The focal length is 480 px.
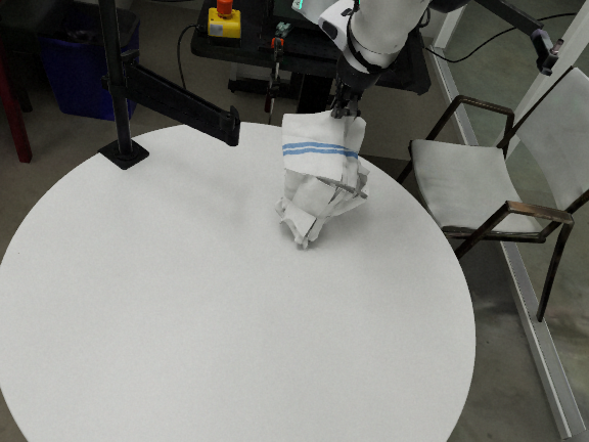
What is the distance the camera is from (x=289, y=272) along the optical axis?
95.3 cm

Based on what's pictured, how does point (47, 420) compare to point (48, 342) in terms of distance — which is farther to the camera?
point (48, 342)

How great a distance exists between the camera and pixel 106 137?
2.085 meters

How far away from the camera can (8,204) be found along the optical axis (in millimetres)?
1782

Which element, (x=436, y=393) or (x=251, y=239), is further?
(x=251, y=239)

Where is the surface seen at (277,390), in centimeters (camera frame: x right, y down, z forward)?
(-2.8, 28.1, 79.9)

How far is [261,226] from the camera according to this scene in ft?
3.332

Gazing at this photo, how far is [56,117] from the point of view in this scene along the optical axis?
6.926 feet

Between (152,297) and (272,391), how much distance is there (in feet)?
0.891

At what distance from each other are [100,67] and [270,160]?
1.154m

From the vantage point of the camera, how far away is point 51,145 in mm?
2000

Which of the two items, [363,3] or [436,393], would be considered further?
[436,393]

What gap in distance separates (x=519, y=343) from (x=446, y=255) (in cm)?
96.4

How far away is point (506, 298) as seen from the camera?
6.255 ft

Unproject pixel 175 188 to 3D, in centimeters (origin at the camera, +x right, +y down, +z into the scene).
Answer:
(-25.7, -6.9, 104.2)

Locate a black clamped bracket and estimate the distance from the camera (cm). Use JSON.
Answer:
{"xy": [162, 100], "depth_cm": 91.3}

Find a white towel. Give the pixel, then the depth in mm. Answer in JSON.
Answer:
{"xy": [317, 167], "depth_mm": 910}

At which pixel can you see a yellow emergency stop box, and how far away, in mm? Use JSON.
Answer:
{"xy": [229, 26], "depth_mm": 1129}

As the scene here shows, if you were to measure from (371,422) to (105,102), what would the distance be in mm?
1795

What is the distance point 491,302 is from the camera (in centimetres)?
188.0
